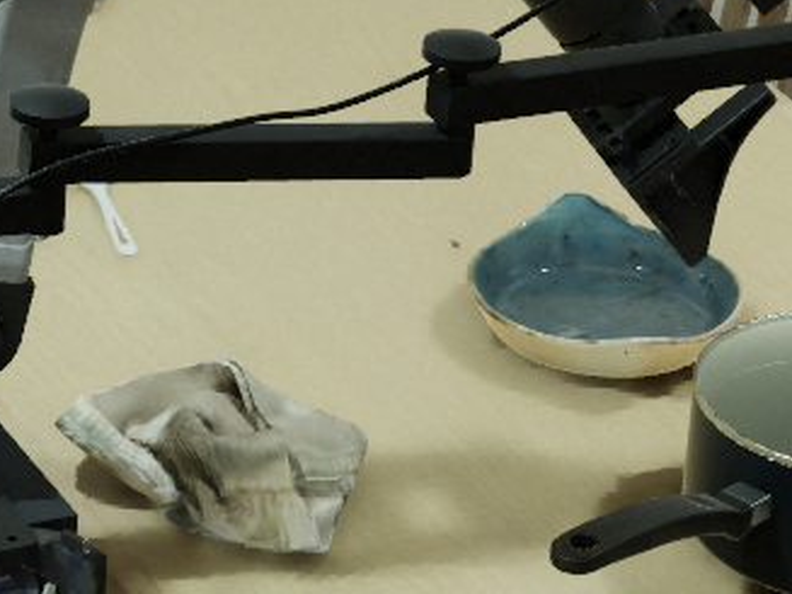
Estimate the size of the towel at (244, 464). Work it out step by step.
Actual span ≈ 16.8 cm
Endpoints: (107, 388), (339, 516)
Apparent span = √((339 - 107)² + (516 - 388)²) = 265 px
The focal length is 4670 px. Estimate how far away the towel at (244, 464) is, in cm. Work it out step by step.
Distance = focal length · actual span / apparent span = 4670 · 16.8 / 265 = 296.1 cm
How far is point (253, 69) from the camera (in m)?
3.441
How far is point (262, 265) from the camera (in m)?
3.155
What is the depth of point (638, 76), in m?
2.268
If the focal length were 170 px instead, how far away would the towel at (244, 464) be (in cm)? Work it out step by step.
Distance = focal length · actual span / apparent span = 170 · 16.8 / 265 = 10.8 cm
